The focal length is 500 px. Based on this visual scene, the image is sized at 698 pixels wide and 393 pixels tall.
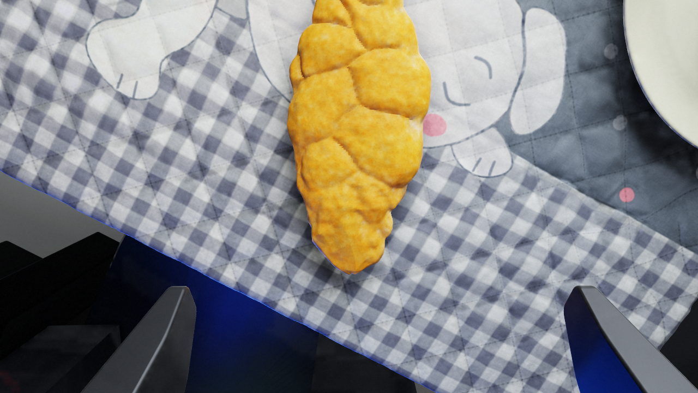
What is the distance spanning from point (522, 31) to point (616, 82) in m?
0.068

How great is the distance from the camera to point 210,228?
32.9 cm

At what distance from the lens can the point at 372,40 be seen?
0.273 m

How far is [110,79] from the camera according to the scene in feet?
1.025

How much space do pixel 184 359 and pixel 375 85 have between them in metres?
0.200

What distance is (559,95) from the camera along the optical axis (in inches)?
12.30

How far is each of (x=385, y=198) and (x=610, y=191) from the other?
153 millimetres

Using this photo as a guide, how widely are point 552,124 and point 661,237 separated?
107mm

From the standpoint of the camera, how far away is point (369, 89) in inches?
10.89

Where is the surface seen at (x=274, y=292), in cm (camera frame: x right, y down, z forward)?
(-5.0, 6.5, 33.7)

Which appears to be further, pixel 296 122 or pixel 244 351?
pixel 244 351

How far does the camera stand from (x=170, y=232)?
1.086 feet

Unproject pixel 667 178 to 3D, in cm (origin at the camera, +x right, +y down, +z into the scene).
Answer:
(20.5, -1.2, 32.1)

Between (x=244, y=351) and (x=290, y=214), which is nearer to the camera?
(x=290, y=214)

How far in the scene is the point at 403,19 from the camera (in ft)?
0.907

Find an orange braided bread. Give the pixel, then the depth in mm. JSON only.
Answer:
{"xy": [383, 84], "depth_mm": 275}

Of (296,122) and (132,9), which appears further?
(132,9)

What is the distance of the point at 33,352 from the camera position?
790 mm
